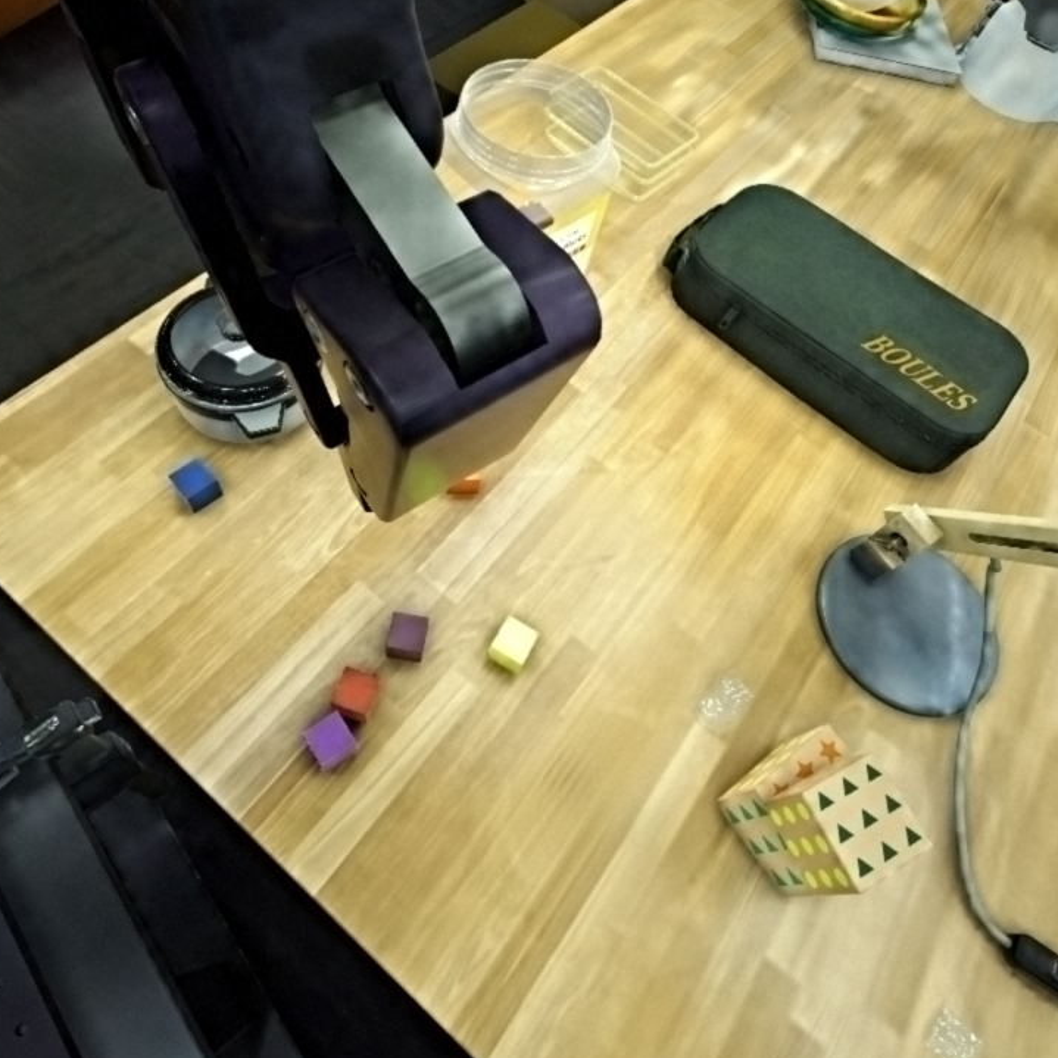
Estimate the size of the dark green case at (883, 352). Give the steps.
Actual span ≈ 31.9 cm
Edge pixels: (687, 226), (996, 426)
Span in pixels = √((996 − 687)² + (426 − 226)²) = 368 px
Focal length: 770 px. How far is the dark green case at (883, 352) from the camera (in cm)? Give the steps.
Distance from the camera = focal length × actual span / span in pixels = 770 × 31.9 / 368 = 66.7 cm
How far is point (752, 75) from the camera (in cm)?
99.5
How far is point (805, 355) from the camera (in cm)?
68.8
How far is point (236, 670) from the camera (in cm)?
52.9
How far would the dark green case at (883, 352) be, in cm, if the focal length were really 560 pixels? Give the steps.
Distance from the camera = focal length × actual span / span in pixels = 560 × 31.9 / 368 = 48.5 cm
